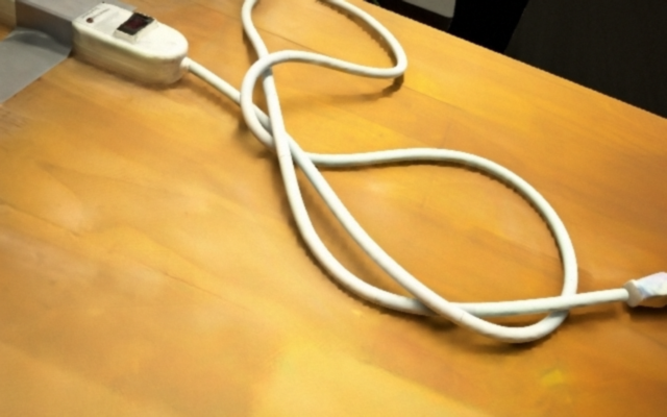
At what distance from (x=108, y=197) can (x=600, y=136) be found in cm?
45.4

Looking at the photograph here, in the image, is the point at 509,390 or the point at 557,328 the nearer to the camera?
the point at 509,390

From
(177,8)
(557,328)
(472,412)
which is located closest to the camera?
(472,412)

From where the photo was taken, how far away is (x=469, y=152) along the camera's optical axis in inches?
21.36

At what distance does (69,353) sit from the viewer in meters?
0.319

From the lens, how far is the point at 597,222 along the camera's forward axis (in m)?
0.515

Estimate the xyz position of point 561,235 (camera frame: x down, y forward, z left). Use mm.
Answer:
(19, 477, -166)

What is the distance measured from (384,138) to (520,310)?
7.49 inches

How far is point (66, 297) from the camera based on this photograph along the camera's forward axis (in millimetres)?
342

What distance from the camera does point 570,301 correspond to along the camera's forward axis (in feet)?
1.349

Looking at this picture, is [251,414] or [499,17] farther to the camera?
[499,17]

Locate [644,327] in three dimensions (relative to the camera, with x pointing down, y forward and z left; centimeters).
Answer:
(8.0, 43.9, -20.9)

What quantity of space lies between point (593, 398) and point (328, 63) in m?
0.308

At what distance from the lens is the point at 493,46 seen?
182.4cm

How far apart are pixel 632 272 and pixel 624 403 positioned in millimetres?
126

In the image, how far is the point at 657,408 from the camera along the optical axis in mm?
389

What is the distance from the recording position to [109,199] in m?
0.401
